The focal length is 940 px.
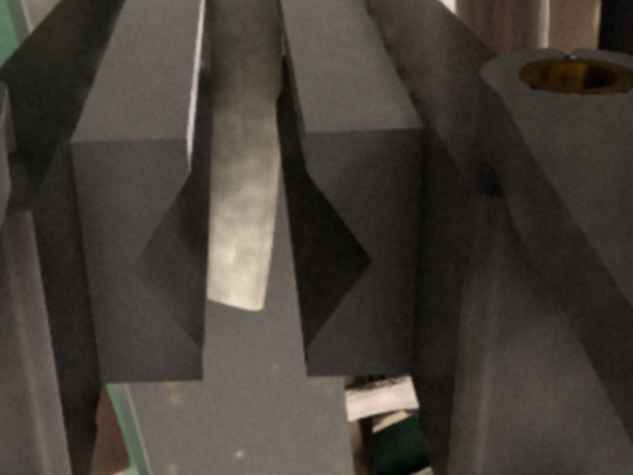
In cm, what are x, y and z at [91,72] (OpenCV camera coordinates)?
(-1.7, -1.2, 6.9)

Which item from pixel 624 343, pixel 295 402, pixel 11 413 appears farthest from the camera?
pixel 295 402

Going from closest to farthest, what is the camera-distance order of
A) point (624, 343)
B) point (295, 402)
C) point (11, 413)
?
point (624, 343) → point (11, 413) → point (295, 402)

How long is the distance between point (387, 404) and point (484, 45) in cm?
36.1

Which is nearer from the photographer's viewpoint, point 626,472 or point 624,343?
point 624,343

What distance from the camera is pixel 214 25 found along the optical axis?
10.8 cm

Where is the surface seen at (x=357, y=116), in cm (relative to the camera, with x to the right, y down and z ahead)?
(0.3, -0.8, 6.2)

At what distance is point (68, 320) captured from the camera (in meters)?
0.056

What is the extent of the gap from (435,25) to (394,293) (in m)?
0.024

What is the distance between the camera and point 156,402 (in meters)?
0.169

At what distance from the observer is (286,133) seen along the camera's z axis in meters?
0.101

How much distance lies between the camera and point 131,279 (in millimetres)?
64

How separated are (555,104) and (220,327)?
127 mm

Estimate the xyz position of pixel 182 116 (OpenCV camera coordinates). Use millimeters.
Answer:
(-9, -8, 63)

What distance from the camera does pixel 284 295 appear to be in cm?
17.2

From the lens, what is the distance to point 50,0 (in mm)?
124

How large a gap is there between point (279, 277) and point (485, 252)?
0.395ft

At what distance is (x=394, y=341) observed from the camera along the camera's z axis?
0.068 meters

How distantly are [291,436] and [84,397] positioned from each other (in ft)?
0.439

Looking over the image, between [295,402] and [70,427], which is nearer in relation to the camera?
[70,427]

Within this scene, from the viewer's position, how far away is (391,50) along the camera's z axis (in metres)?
0.073

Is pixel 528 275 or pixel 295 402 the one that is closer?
pixel 528 275
